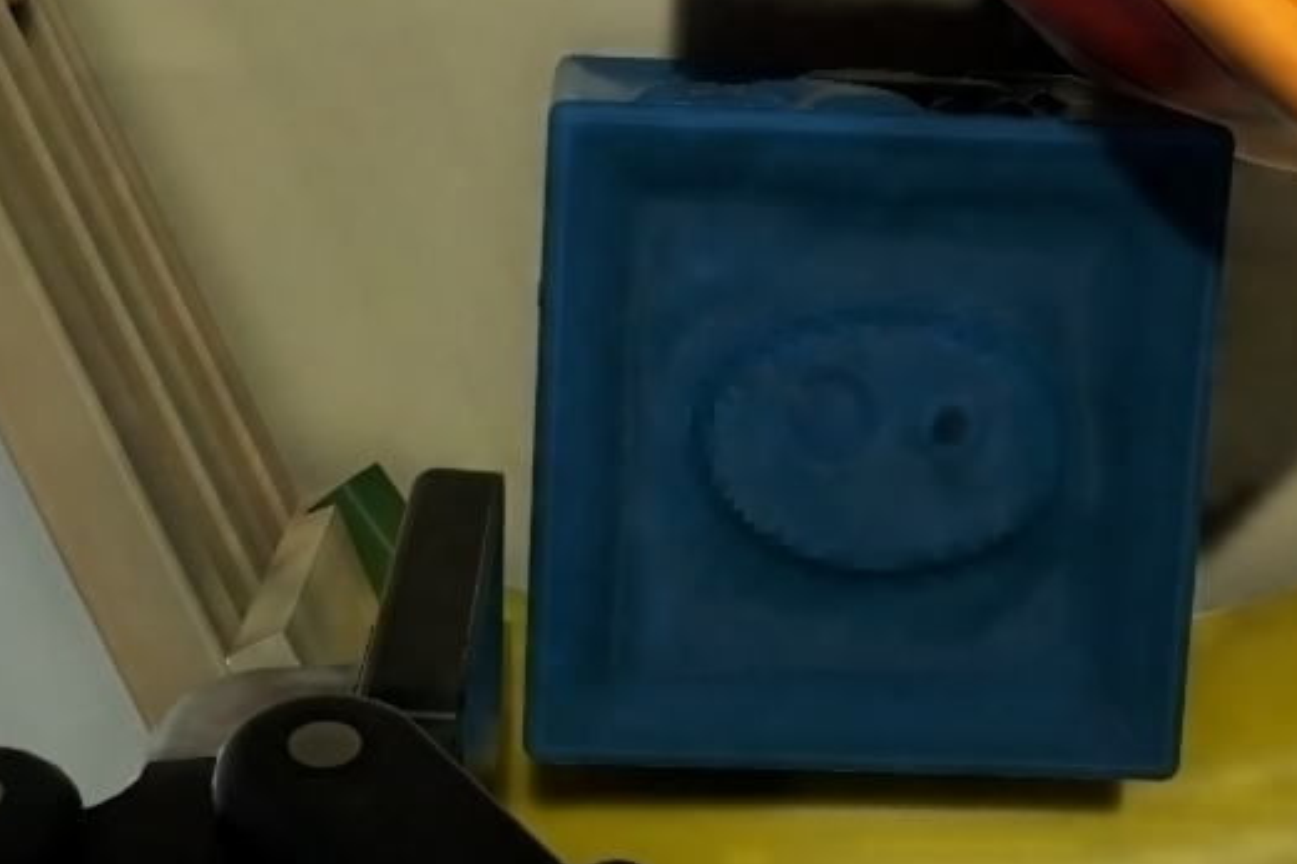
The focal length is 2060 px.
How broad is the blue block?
5.4 cm

